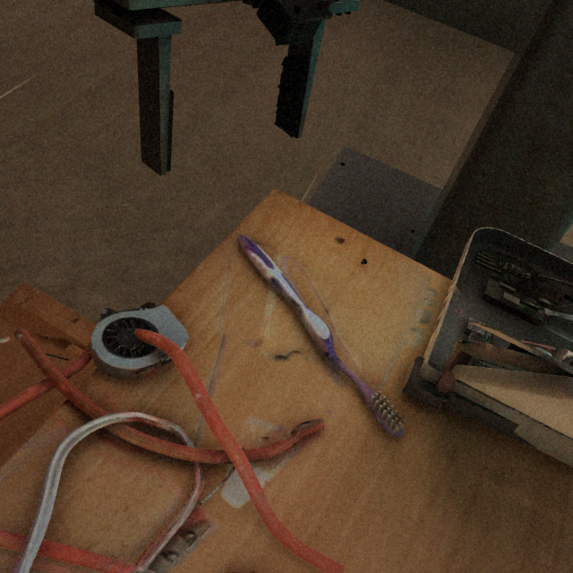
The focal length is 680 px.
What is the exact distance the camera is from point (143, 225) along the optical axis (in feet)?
5.24

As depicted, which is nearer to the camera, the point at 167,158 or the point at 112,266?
the point at 167,158

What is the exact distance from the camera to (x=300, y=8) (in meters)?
0.33

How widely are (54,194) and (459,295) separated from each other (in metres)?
1.28

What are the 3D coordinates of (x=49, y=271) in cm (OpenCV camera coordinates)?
(-49.4, -3.1, 142.6)

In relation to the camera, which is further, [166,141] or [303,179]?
[303,179]

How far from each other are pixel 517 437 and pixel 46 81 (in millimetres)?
1803

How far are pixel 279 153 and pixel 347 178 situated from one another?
0.80 meters

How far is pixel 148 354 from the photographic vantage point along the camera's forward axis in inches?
16.07

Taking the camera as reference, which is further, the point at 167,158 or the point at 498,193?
the point at 498,193

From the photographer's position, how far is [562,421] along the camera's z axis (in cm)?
33.5

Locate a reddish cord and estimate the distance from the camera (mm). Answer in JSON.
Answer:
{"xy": [138, 439], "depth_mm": 368}

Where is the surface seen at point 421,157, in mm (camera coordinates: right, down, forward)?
(420, -403, 2127)

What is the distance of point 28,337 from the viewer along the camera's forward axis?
403 mm

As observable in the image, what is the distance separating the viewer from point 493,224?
0.86m

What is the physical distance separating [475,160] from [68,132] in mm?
1261

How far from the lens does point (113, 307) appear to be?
4.597ft

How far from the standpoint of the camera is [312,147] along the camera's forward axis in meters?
2.01

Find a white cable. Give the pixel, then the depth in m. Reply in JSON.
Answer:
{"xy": [28, 553], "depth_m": 0.291}
